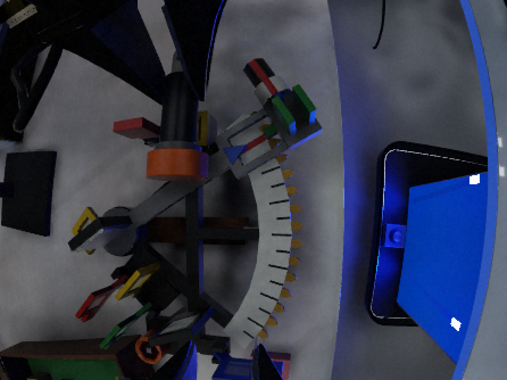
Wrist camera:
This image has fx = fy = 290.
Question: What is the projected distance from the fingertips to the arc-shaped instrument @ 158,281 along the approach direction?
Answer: 7 cm

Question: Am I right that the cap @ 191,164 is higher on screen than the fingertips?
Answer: yes

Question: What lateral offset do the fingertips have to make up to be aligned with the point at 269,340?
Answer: 2 cm right

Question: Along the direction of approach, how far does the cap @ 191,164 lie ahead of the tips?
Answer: 6 cm

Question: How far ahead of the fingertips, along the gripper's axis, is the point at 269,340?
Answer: 8 cm

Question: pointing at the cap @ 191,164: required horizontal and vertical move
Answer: 2 cm left, 6 cm up

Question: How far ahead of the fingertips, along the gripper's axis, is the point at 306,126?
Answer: 8 cm

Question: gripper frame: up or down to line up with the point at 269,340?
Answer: down

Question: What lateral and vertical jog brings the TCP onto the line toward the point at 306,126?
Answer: 4 cm right, 8 cm up

